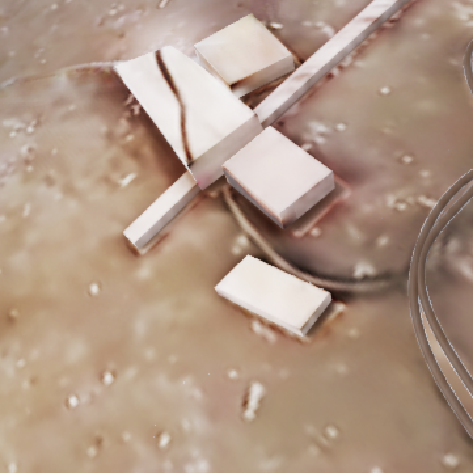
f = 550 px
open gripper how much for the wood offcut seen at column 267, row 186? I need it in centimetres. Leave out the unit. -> 7.2
